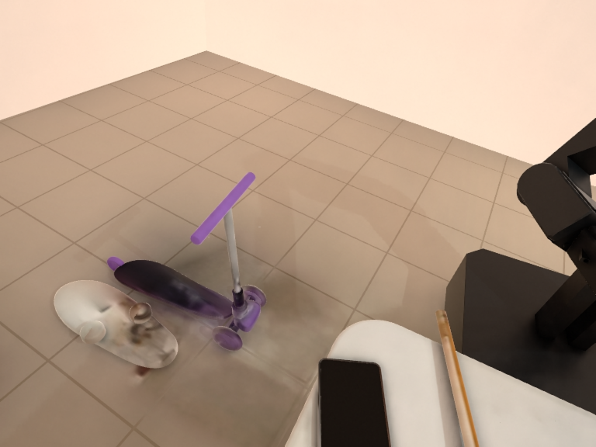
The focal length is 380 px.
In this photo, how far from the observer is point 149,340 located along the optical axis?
1.261 metres

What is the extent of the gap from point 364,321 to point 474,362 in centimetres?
17.4

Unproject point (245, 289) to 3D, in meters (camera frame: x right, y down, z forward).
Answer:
(-0.194, 0.243, 1.406)

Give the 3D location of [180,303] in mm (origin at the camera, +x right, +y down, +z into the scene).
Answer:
(-427, 289, 1378)

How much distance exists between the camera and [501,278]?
4.535 ft

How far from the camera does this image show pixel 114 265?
149.3cm

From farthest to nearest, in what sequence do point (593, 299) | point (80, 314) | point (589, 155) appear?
point (80, 314) → point (593, 299) → point (589, 155)

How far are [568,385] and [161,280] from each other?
1.370 meters

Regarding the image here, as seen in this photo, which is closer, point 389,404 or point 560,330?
point 389,404

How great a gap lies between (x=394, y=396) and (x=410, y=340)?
10.0 centimetres

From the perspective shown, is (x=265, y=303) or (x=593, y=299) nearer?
(x=593, y=299)

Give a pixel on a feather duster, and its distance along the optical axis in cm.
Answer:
(455,369), 54.1 cm

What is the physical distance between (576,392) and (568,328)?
219 mm

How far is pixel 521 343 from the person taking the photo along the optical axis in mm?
1185

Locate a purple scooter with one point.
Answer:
(161, 282)

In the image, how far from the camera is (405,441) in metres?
0.483

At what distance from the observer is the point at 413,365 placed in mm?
564

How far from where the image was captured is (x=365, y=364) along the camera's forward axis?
54.6cm

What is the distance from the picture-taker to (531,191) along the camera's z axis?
74.8 cm
